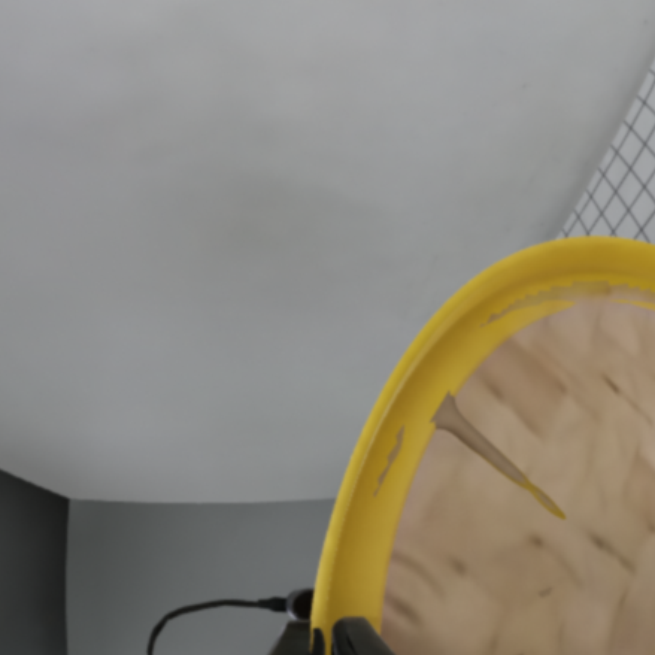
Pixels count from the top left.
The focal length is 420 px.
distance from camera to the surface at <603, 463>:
10 cm.
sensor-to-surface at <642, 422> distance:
11 cm.
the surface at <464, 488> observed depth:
9 cm.
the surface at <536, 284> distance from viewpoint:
12 cm.
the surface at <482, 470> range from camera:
9 cm.
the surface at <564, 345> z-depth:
11 cm.
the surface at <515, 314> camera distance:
11 cm.
